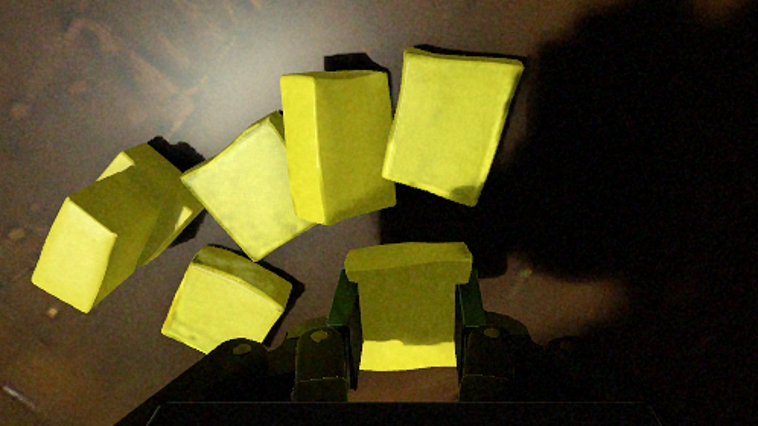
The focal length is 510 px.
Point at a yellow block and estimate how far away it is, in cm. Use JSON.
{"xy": [419, 309], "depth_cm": 16.9}
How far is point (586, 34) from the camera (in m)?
0.188
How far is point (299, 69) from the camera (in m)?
0.195
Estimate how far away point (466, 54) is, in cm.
19.1
